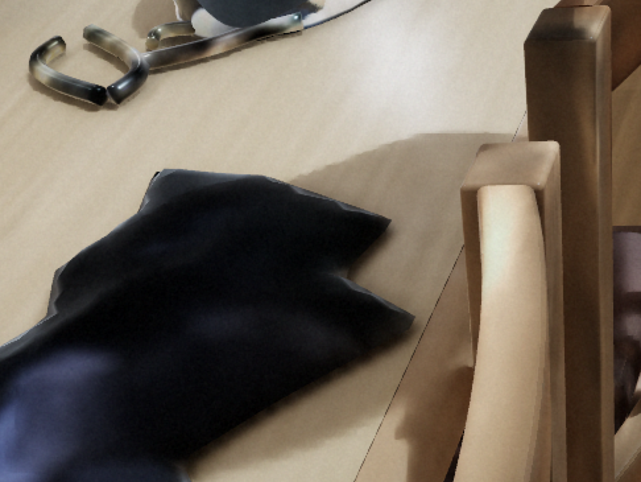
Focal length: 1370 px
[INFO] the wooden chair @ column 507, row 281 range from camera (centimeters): 44.8
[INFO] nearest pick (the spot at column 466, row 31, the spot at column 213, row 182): spot at column 213, row 182
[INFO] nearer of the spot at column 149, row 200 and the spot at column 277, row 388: spot at column 277, row 388
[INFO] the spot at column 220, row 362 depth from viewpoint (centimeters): 60.1
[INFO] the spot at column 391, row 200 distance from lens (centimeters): 70.9
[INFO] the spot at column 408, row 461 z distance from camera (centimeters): 54.8
